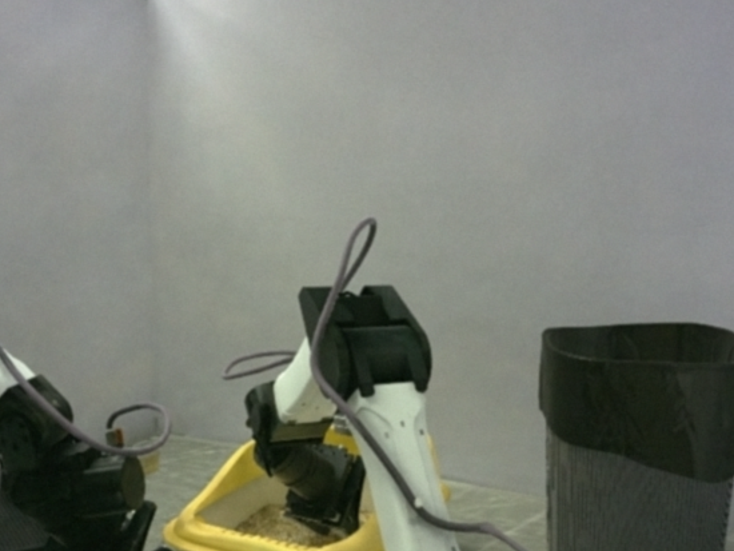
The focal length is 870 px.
With the trash bin @ (657, 395) as zero, what's the depth of the spot at pixel (3, 319)? A rough figure will do. Write numbers in words.
Answer:
forty centimetres
What's the distance from my viewpoint to the spot at pixel (373, 171)? A rough figure will do. Write numbers in words.
Answer:
one hundred fifty-one centimetres
how far away is the spot at pixel (83, 66) from the camera in this shot
A rough figure will do. Write numbers in words.
Answer:
one hundred fifty-two centimetres
Which is nearer in depth, the spot at pixel (498, 502) or the spot at pixel (238, 390)?
Answer:
the spot at pixel (498, 502)
